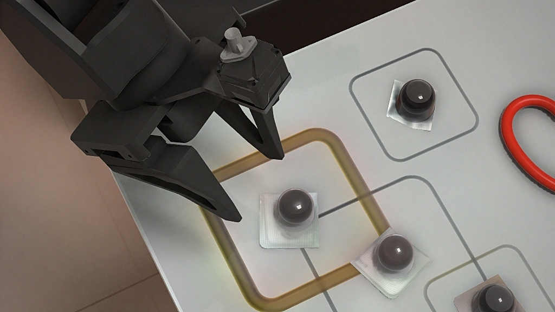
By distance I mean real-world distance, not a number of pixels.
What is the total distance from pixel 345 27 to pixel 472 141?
14.62 inches

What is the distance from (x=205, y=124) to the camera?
0.75 metres

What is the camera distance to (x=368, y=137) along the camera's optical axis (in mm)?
750

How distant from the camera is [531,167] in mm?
735

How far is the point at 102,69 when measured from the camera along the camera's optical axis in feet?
1.84

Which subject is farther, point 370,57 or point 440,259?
point 370,57

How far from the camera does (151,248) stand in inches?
28.02

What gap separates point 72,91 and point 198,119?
6.8 cm

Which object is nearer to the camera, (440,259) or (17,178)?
(440,259)

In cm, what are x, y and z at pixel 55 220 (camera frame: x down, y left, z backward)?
(6.7, 23.2, -116.4)

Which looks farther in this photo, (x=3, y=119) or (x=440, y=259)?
(x=3, y=119)

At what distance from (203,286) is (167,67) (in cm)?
17.3

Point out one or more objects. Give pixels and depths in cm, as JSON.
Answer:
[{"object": "red handled scissors", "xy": [518, 156], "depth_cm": 73.9}]

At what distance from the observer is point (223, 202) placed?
63.1 cm

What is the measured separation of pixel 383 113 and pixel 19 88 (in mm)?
591

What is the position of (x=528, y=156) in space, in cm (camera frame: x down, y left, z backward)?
(0.1, -16.9, -74.8)

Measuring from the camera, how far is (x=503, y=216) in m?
0.73

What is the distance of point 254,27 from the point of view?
1.01 metres
